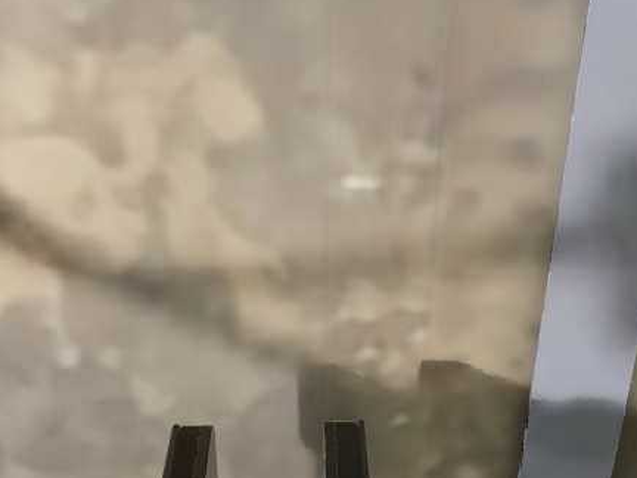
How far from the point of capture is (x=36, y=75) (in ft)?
0.50

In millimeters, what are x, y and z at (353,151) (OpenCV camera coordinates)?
(6, -16, 158)

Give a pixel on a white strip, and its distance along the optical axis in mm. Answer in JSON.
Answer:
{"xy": [617, 183], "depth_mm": 159}

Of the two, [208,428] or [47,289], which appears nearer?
[208,428]

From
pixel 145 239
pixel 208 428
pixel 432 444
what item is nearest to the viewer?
pixel 208 428

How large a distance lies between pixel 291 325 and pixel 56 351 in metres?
0.05

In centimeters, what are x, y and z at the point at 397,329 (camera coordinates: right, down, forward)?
(1.6, 1.8, 17.4)

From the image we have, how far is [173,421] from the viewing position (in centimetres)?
18.3

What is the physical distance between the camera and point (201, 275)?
0.17 metres

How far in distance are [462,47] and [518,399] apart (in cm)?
7.5

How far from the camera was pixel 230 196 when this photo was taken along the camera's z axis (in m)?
0.16

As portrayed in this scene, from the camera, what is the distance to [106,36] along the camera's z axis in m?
0.15

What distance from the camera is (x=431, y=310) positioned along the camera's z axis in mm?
172

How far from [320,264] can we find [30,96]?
6.1 cm

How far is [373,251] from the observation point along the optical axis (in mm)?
167

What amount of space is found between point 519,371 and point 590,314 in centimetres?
1.9

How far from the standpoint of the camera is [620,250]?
165mm

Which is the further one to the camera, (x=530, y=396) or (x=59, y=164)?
(x=530, y=396)
